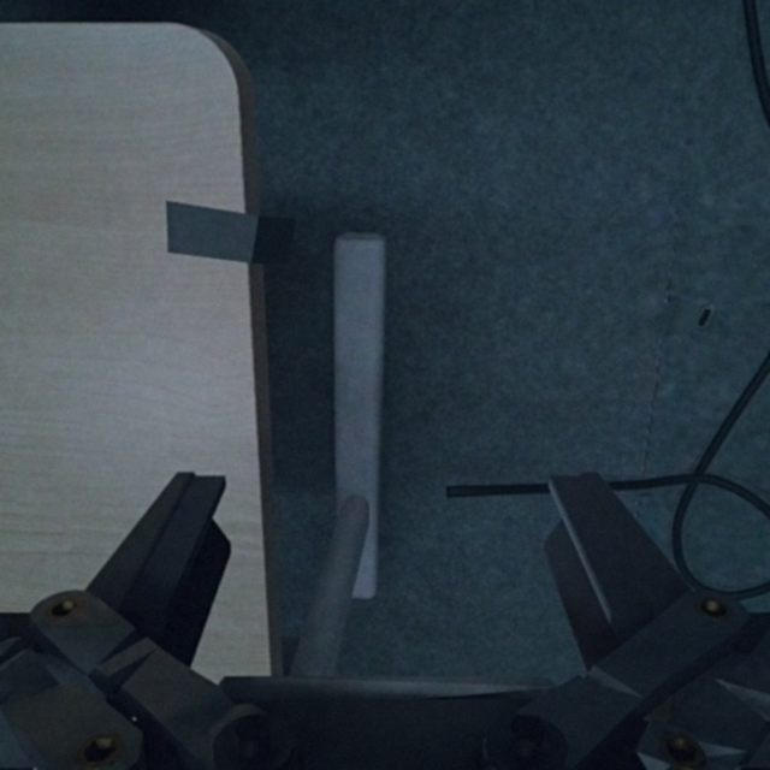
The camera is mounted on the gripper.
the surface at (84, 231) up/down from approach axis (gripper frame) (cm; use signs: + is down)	-4.5
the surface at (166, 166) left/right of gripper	left
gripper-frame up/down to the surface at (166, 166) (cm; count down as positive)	-7.3
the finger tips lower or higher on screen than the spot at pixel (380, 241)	lower
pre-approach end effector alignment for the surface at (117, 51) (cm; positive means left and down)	[+11.1, -11.9]
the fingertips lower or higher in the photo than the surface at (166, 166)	lower
